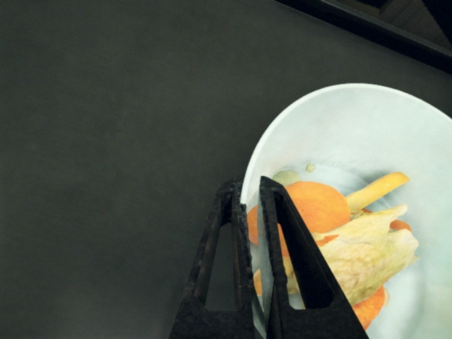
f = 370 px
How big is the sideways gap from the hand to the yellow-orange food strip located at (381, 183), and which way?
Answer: 63 mm right.
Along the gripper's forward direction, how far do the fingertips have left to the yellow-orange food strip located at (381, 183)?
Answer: About 38 mm.
